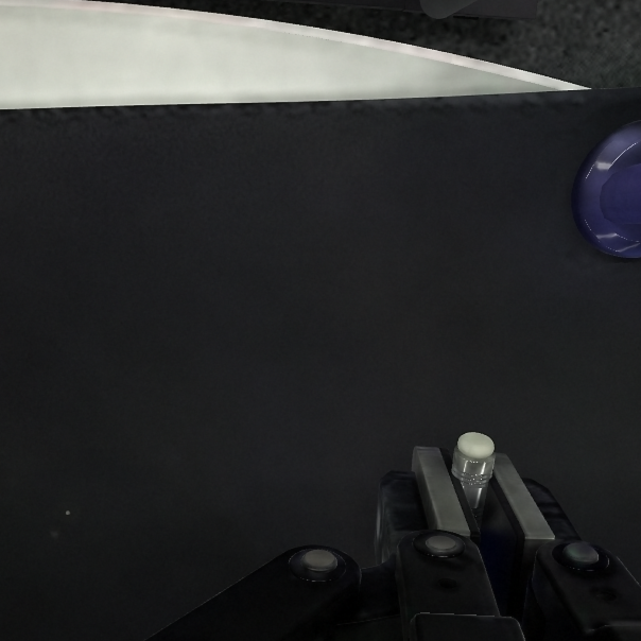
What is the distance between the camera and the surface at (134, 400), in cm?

About 19.7 centimeters from the camera.

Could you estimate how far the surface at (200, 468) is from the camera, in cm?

About 20.2 centimeters.

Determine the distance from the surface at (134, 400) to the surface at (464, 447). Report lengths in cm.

Around 8.9 centimeters, point to point.

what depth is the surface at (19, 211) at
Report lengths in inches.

Its depth is about 7.3 inches.

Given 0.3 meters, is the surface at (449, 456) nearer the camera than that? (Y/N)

Y

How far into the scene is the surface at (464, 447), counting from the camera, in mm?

Somewhere near 143 millimeters.

